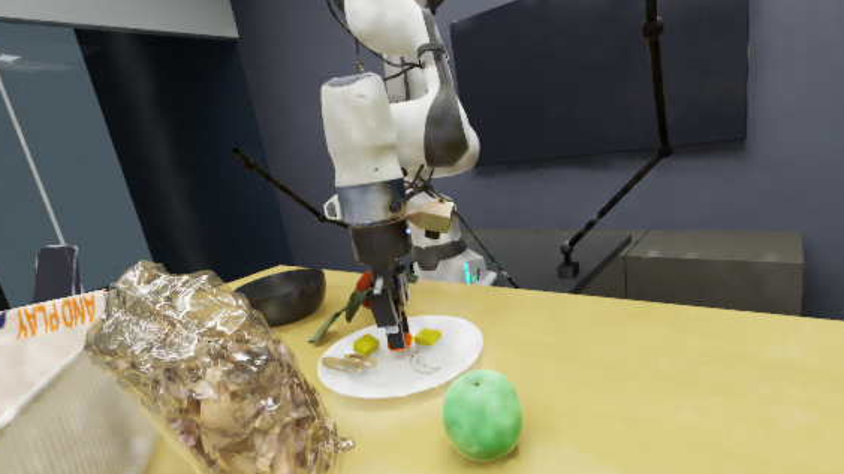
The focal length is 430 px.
### What distance is there between the red ball-shaped produce near <364, 283> and the green apple near <484, 411>, in centimetres?
Approximately 44.3 centimeters

### Can I get the width of the green apple, in centimetres?
Approximately 7.4 centimeters

### From the camera, how far is the red ball-shaped produce near <364, 283>, in centimetres?
Approximately 76.1 centimeters

